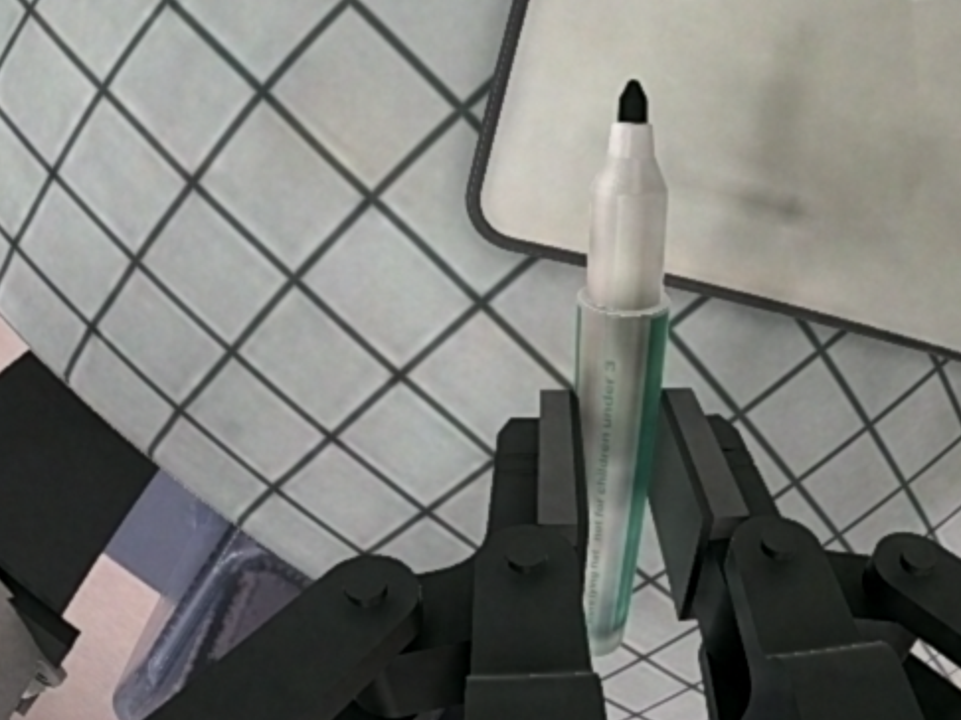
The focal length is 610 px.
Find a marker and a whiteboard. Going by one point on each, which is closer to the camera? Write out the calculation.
Marker: at (604, 311), depth ≈ 9.3 cm
Whiteboard: at (906, 163), depth ≈ 17.0 cm
Compare the depths: 9.3 < 17.0
Closer: marker
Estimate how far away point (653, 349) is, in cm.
9.6
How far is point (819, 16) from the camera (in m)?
0.151
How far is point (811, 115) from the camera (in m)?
0.164
